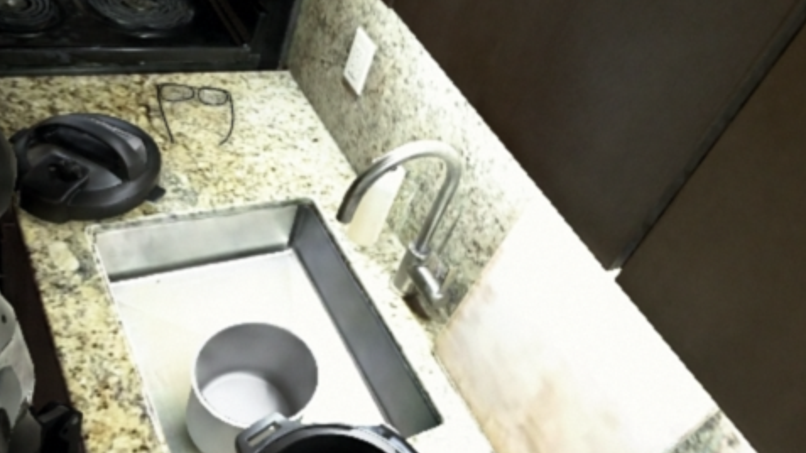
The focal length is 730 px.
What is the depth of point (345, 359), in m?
1.350
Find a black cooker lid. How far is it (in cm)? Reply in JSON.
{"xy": [49, 180], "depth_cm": 112.7}
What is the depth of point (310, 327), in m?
1.381
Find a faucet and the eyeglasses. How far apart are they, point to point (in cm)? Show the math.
Faucet: at (411, 276), depth ≈ 126.6 cm
Eyeglasses: at (220, 98), depth ≈ 150.1 cm
Difference in the image plane ≈ 53.7 cm
Depth difference = 150.1 - 126.6 = 23.5 cm
Straight-line distance = √(difference in the image plane² + depth difference²) = √(53.7² + 23.5²) = 58.6 cm
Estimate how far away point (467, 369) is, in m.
1.177
